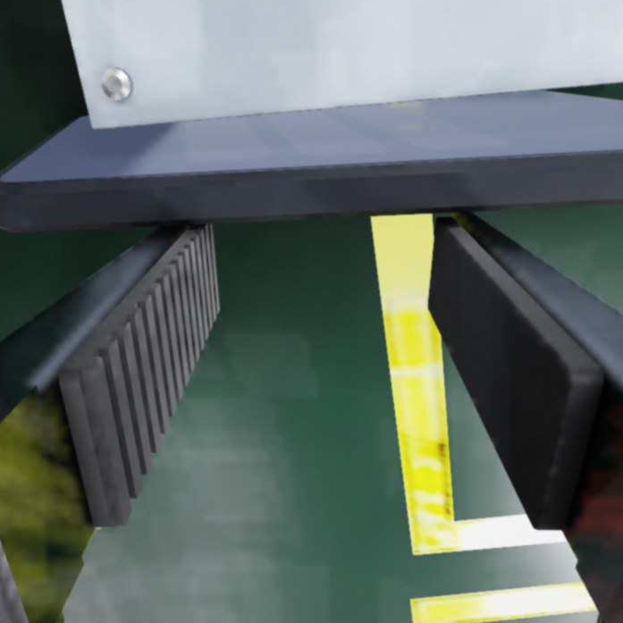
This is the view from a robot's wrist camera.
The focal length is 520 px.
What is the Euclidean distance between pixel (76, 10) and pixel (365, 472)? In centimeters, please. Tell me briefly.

It comes to 20.7cm.

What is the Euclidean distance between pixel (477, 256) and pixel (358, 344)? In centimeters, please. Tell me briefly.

It comes to 13.6cm.

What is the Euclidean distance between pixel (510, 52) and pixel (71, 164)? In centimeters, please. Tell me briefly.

It comes to 8.6cm.

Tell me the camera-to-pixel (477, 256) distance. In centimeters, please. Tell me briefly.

Estimated at 8.1cm.

